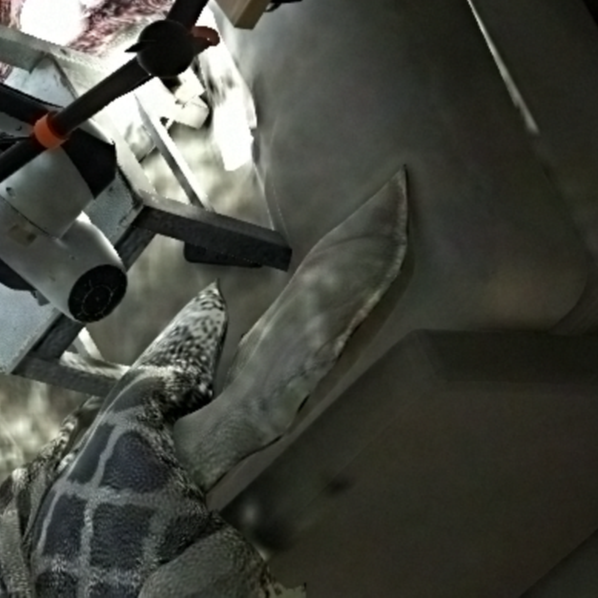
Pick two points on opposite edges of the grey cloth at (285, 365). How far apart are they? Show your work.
Actual size ≈ 37.2 cm
Edge pixels: (192, 481), (410, 210)
Size in pixels = √((410 − 192)² + (481 − 210)²) = 348 px
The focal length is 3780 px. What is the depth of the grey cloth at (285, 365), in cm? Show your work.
Distance = focal length × actual size / size in pixels = 3780 × 37.2 / 348 = 404.1 cm
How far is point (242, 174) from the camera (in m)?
4.356
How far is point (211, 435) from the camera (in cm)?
398.9
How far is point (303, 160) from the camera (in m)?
4.206
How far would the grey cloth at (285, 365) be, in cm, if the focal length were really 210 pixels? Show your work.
Distance = focal length × actual size / size in pixels = 210 × 37.2 / 348 = 22.4 cm
